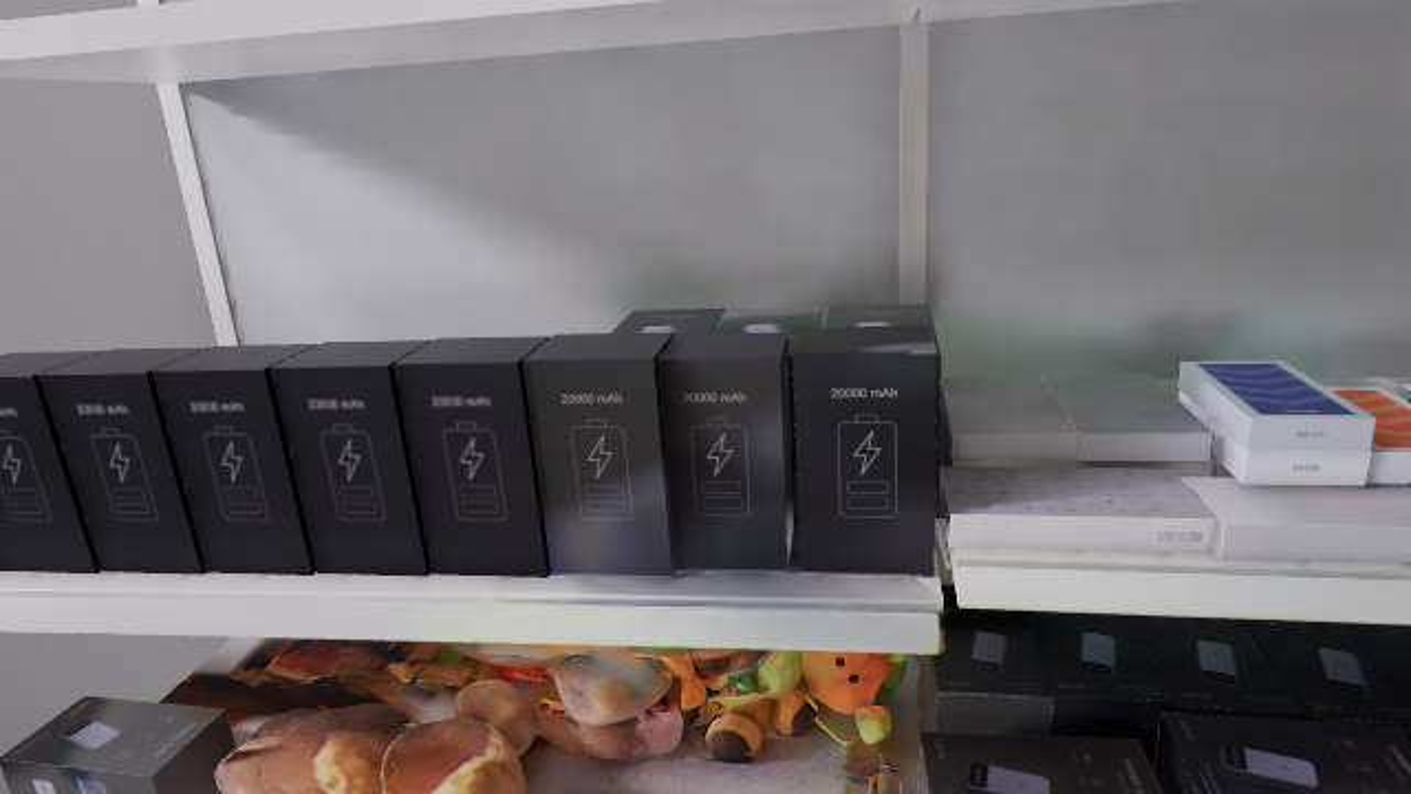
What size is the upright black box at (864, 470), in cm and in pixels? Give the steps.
Real span ≈ 18.6 cm
Opposite edges: (864, 326), (864, 575)
Apparent span = 575 − 326 = 249 px
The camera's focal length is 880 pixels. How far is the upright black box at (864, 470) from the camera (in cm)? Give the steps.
Distance = focal length × real span / apparent span = 880 × 18.6 / 249 = 65.7 cm
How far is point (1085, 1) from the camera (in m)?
0.819
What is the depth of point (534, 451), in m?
0.662
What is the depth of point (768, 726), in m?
0.920
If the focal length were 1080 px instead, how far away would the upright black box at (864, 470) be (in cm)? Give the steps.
Distance = focal length × real span / apparent span = 1080 × 18.6 / 249 = 80.7 cm
